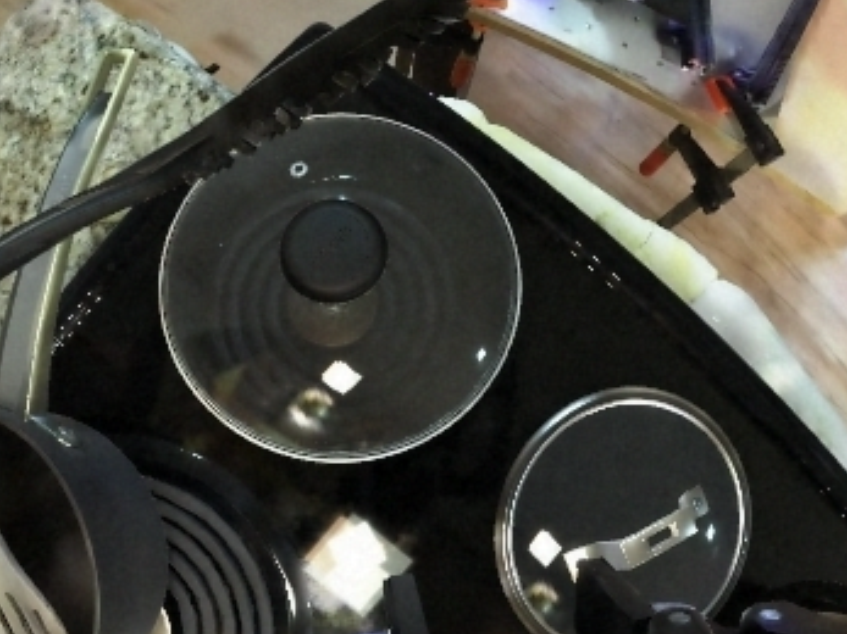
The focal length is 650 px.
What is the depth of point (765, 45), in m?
0.55
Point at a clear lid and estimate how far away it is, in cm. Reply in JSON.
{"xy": [355, 357], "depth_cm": 33.7}
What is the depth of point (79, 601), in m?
0.36
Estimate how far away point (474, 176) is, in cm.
36.4
